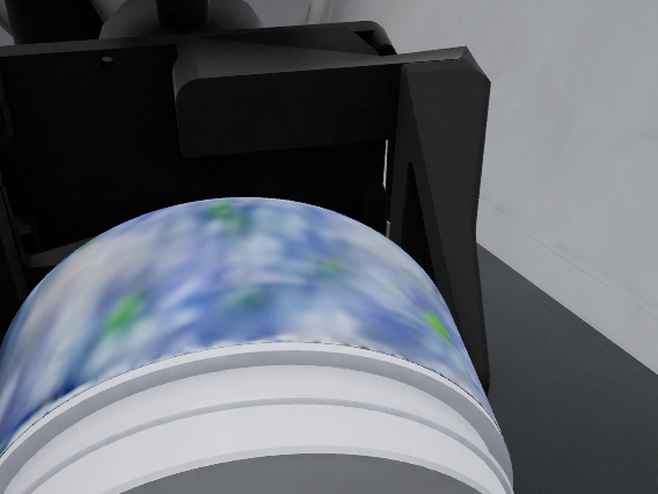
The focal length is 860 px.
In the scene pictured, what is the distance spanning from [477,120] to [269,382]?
0.323 ft

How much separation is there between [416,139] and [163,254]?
7.7cm

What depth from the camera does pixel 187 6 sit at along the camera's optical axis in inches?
8.64

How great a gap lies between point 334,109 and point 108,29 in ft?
0.28

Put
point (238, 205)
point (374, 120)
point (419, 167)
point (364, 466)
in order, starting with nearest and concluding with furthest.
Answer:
point (364, 466)
point (238, 205)
point (419, 167)
point (374, 120)

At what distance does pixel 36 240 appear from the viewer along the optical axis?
22.9 cm

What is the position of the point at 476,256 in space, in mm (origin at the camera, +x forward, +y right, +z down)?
(172, 29, 2)

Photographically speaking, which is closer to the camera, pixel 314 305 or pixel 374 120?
pixel 314 305

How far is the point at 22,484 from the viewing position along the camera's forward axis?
4.41 inches

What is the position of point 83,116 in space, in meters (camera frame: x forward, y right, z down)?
(0.215, -0.061, -0.033)

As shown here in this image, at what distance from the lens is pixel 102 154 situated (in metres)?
0.22

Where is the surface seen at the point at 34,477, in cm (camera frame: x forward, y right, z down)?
(11.1, -3.9, 3.0)

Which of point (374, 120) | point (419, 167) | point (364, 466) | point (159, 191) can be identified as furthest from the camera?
point (159, 191)

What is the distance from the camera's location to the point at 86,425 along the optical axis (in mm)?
113

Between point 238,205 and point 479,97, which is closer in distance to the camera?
point 238,205

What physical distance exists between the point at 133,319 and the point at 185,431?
0.069ft

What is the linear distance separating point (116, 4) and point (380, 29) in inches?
3.37

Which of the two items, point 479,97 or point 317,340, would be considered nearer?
point 317,340

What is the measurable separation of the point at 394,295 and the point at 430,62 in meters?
0.08

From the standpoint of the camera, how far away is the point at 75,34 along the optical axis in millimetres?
278

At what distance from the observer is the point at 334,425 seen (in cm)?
10.8

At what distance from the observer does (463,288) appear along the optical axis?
0.548 ft

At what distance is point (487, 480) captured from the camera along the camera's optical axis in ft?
0.39
